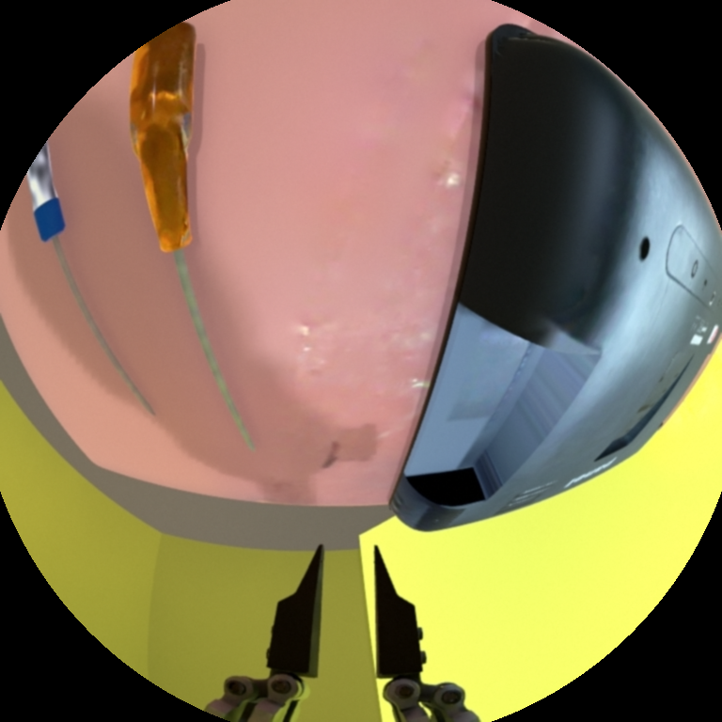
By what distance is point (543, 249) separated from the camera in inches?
2.44

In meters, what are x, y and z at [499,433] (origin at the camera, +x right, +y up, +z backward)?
(0.092, -0.048, -0.155)

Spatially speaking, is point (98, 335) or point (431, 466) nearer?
point (98, 335)

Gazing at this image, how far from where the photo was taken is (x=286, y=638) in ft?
0.151

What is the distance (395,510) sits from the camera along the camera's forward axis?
0.215 metres

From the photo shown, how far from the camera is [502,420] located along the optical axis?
0.149m

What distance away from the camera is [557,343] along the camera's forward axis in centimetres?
7.4

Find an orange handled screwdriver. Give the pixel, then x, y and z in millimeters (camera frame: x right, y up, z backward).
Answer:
(172, 133), at (-57, 69, -44)

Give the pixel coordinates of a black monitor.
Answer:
(575,331)

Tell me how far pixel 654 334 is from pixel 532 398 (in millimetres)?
83

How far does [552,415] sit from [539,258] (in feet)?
0.279

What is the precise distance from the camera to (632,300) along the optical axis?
0.062 metres

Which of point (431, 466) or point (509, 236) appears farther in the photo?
point (431, 466)

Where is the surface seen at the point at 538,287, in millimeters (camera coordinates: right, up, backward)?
(56, 23, -69)

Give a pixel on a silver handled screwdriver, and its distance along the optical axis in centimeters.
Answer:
(111,357), 10.2 centimeters

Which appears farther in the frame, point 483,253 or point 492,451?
point 492,451

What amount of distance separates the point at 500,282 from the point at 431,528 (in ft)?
0.692

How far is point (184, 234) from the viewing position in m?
0.071

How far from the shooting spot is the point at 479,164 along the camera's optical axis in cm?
6.7

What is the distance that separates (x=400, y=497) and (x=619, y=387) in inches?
7.10
